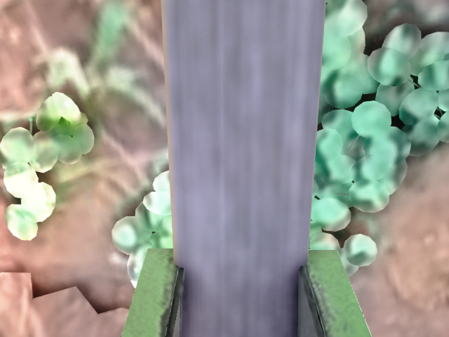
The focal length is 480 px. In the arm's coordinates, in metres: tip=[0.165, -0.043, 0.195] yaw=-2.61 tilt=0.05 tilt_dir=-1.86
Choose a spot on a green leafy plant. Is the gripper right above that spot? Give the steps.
Green leafy plant: pixel (364, 161)
Spot straight below the gripper: (223, 166)
Offset right in the image ≈ 0.056 m
Offset up in the image ≈ 0.003 m
Image right, in the arm's axes = (cos(yaw), sin(yaw)) = (cos(-2.61), sin(-2.61)) = (-0.862, -0.507)
Image up, in the arm's axes = (-sin(yaw), cos(yaw)) = (0.507, -0.862)
Move = offset right · image right + offset up · image up = 0.056 · (-0.862, -0.507) + 0.003 · (0.507, -0.862) = (-0.047, -0.031) m
Goal = tip + move = (0.165, -0.043) + (-0.047, -0.031) = (0.118, -0.074) m
Distance to move = √((-0.047)² + (-0.031)²) = 0.056 m
Lined up (within 0.02 m)? 0.056 ≥ 0.02, so no
